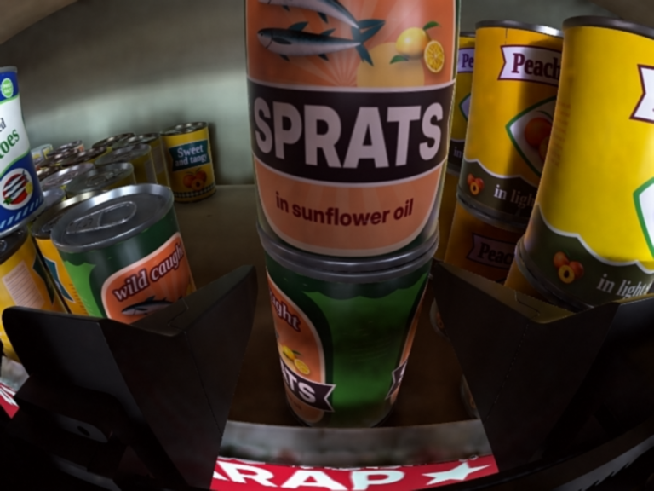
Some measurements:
The point at [588, 229] sits 65 mm from the camera.
Comparing how far the point at [297, 143] and the yellow can at [192, 151] are from the camera, the nearer is the point at [297, 143].
The depth of the point at [565, 21] is 56 mm.
Looking through the camera, the point at [0, 136] is about 94 mm away.
The camera sees the point at [371, 230] at a depth of 67 mm.
